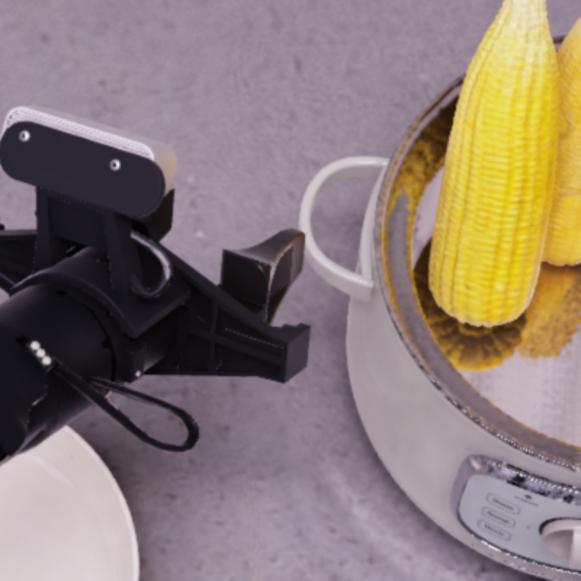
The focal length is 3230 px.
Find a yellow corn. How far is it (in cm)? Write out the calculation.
Pixel: (522, 60)
Edge pixels: (446, 152), (554, 170)
Span in the image = sqrt((554 - 446)^2 + (170 - 152)^2) = 109 px
Actual span: about 5.2 cm
Depth = focal length * actual span / span in the image = 3230 * 5.2 / 109 = 154.1 cm
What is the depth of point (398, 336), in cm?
149.6
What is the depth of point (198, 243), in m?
1.670
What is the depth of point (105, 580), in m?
1.568
